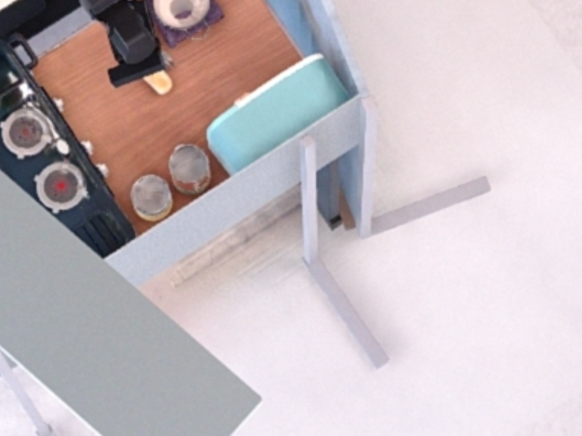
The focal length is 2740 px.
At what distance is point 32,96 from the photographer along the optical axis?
4620mm

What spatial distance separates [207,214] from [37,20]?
2.930ft

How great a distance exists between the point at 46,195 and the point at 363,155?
556 millimetres

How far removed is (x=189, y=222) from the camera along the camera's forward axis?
450.1 centimetres

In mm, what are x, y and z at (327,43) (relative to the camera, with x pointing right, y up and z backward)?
(62, 295, -4639)

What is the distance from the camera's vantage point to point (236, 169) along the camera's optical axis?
4496 mm

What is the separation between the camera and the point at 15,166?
4594 millimetres

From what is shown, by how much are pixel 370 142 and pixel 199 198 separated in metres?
0.372

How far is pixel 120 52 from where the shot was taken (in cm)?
439.1

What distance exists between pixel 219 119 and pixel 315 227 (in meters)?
0.579

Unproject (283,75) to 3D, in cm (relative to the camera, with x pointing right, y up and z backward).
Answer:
(-1.2, 23.5, -450.8)

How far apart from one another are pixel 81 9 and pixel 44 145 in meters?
0.905

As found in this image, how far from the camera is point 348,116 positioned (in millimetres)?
4521

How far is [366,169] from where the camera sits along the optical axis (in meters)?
4.813

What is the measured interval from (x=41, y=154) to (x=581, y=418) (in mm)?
1267

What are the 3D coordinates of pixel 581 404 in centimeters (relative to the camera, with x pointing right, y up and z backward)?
(55.4, -35.7, -525.3)

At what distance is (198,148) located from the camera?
4.555 meters

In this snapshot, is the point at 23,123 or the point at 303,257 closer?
the point at 23,123

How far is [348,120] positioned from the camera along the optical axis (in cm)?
454.8
